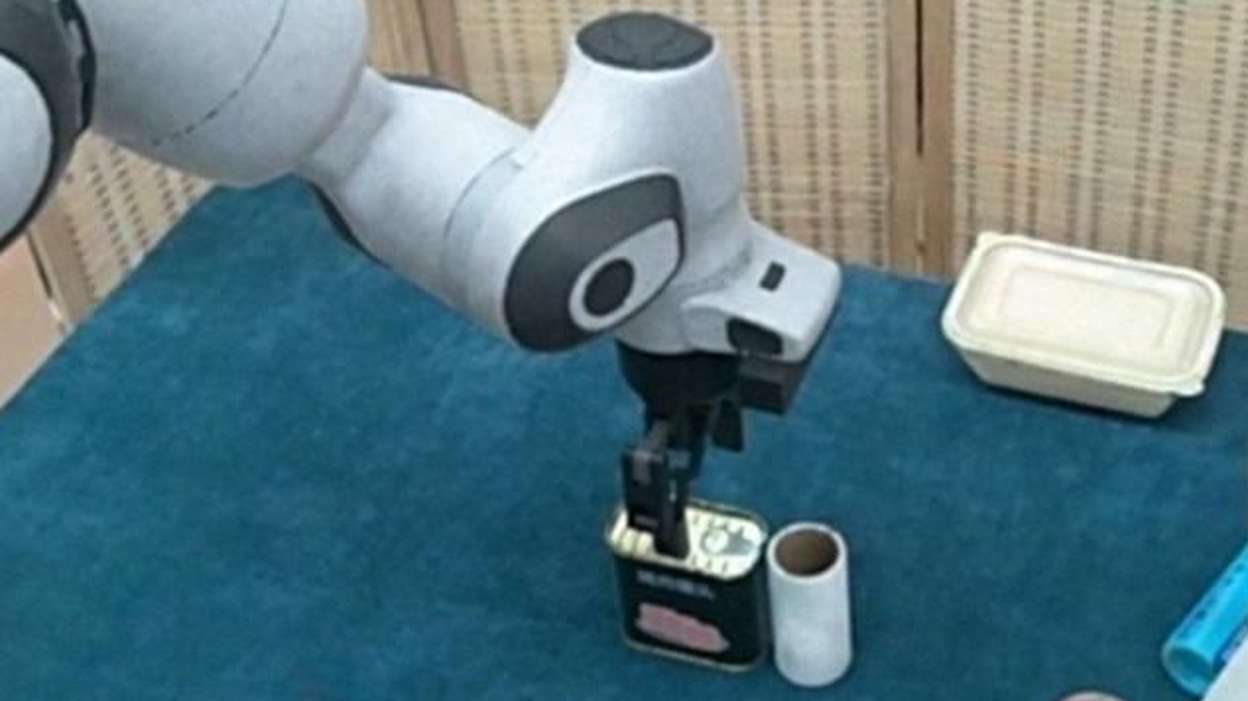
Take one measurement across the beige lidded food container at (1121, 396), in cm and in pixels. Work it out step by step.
Actual size ~ 14.2 cm
Edge pixels: (966, 361), (1169, 405)
Apparent size = sqrt((1169 - 966)**2 + (405 - 361)**2) = 208 px
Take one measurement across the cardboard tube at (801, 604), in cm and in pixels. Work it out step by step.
Actual size ~ 4.6 cm
Edge pixels: (772, 606), (848, 602)
Apparent size = sqrt((848 - 772)**2 + (606 - 602)**2) = 76 px
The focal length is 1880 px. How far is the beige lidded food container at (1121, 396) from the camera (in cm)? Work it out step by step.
Distance from the camera = focal length * actual size / apparent size = 1880 * 14.2 / 208 = 128.3 cm
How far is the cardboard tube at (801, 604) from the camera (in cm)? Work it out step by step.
Distance from the camera = focal length * actual size / apparent size = 1880 * 4.6 / 76 = 113.8 cm
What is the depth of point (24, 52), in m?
0.560
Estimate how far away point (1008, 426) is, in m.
1.331
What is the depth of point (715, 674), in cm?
118.2
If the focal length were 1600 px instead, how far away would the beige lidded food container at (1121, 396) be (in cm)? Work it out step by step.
Distance from the camera = focal length * actual size / apparent size = 1600 * 14.2 / 208 = 109.2 cm
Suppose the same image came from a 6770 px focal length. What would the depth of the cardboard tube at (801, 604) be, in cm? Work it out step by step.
Distance from the camera = focal length * actual size / apparent size = 6770 * 4.6 / 76 = 409.8 cm
